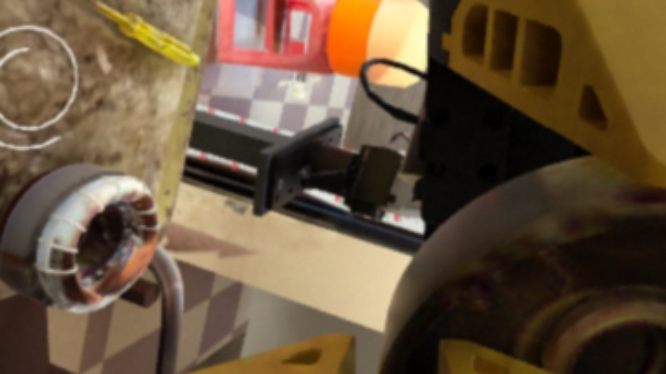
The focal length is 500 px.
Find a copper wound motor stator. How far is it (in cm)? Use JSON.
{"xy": [114, 244], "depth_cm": 33.4}
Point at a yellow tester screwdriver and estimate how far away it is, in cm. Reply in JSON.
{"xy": [177, 48], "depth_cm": 36.3}
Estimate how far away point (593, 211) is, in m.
0.062
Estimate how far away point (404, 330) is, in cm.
7.2
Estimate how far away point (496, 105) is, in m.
0.137
